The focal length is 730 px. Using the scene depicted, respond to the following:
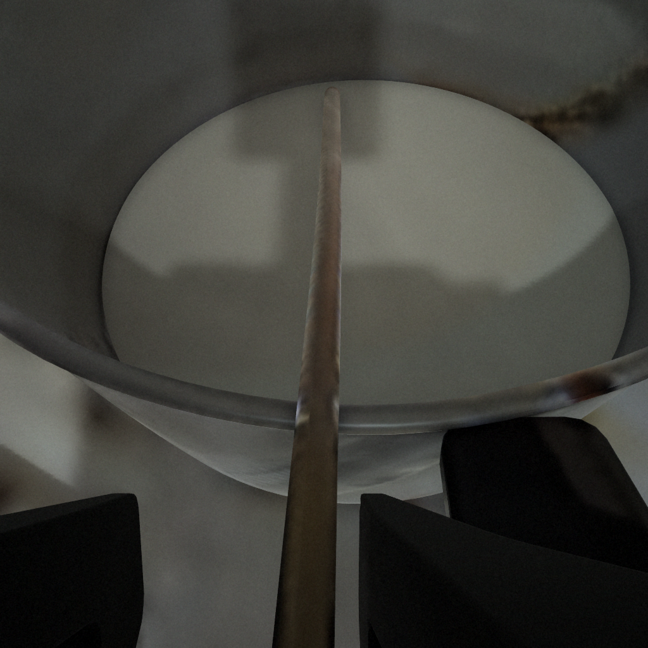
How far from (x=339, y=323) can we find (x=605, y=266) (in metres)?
0.122

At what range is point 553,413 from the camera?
0.113 metres

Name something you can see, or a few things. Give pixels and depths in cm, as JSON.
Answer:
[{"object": "wooden skewer", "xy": [312, 602], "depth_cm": 6.1}]

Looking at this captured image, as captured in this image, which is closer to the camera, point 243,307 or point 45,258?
point 45,258

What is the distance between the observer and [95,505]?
0.065m

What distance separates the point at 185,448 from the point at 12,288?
0.048 meters

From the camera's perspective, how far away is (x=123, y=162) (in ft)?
0.716

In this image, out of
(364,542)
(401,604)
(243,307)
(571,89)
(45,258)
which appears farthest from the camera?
(571,89)

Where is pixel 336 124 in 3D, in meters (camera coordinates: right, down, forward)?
(0.003, -0.055, 0.201)

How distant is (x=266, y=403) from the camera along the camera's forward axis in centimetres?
9.8

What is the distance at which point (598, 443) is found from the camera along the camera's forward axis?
0.315 feet

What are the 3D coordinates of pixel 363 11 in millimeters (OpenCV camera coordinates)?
(13, -100, 235)

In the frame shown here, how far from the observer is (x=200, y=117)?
0.780ft

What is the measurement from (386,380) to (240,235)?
6.3 centimetres

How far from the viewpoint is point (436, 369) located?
0.184 metres

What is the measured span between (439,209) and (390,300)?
0.037 m

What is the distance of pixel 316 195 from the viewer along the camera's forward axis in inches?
8.67

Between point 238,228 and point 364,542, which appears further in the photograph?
point 238,228
